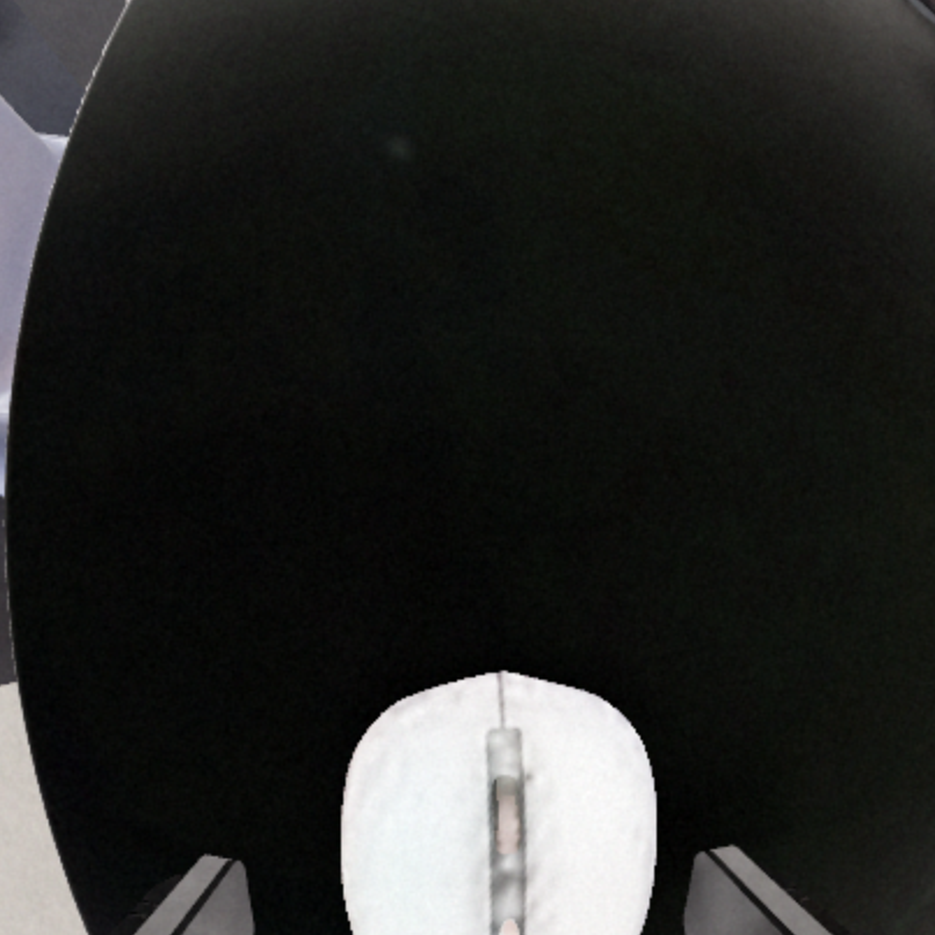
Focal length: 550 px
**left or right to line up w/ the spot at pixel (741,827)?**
right

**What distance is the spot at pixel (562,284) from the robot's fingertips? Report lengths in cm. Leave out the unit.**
13.3

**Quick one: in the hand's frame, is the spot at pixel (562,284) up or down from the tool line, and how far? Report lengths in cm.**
13.0 up

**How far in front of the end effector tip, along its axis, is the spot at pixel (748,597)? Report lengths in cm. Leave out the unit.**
1.8

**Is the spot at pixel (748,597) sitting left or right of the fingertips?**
right

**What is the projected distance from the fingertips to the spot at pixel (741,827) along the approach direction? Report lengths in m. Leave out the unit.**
0.018

